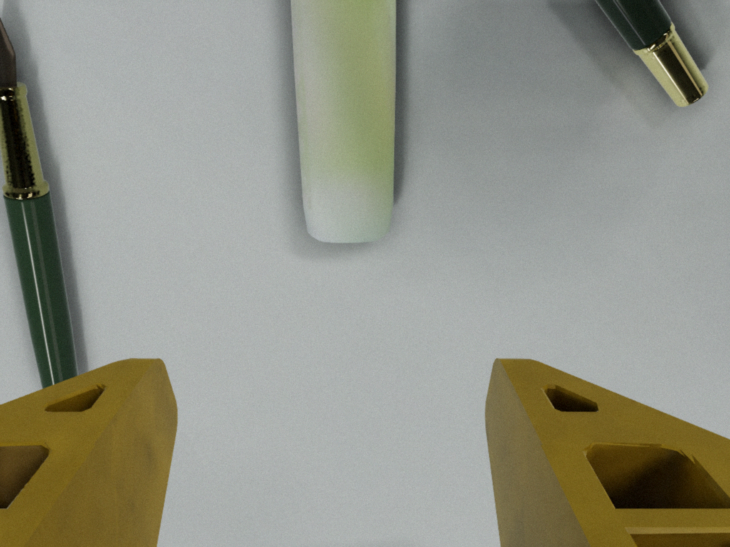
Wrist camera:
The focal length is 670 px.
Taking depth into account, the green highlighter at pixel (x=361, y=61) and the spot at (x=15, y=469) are 120 mm apart.
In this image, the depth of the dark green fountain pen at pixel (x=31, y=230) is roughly 184 mm.
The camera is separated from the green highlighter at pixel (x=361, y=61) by 161 mm.
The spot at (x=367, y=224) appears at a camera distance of 182 mm.
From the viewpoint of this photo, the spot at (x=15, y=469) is 74 mm away.
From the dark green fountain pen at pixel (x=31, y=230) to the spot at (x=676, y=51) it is 174 mm.
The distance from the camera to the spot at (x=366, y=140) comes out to 171 mm.
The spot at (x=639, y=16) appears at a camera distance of 160 mm.
